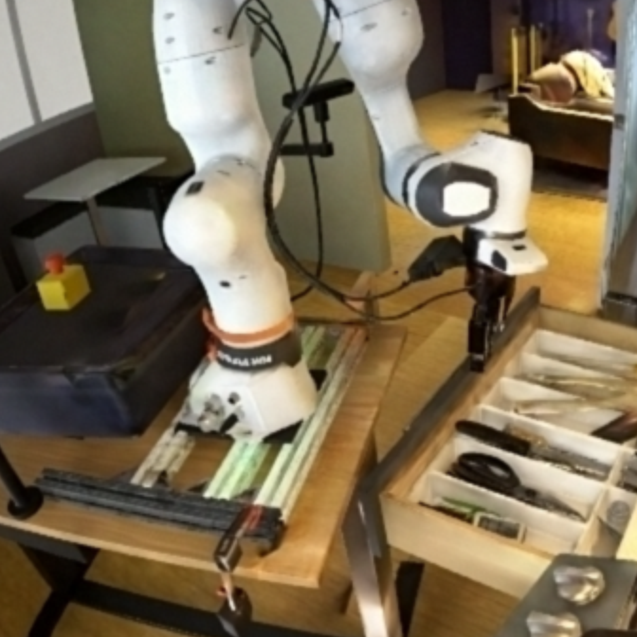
Q: Estimate the camera's range to the knife at (480, 429). Tell me briefly.
A: Close to 97.4 cm.
Q: The utensil drawer at (491, 569) or the point at (516, 425), farther from camera? Tell me briefly.
A: It would be the point at (516, 425).
Q: Can you tell how far the point at (171, 459) is from the camera? Tell me briefly.
A: 87.5 cm.
Q: Judging by depth only, is the point at (609, 609) nearer to the viewer than the point at (541, 444)? Yes or no?
A: Yes
Q: Estimate how far from the lens the point at (406, 617) is. Tell me briefly.
A: The depth is 139.1 cm.
Q: So how far away from us is the point at (382, 99) in this picture? Tell me briefly.
A: Approximately 77.4 cm.
Q: How long would a straight line from the knife at (480, 429) to the point at (609, 400) be? Tell me briefly.
A: 24.8 cm or so.
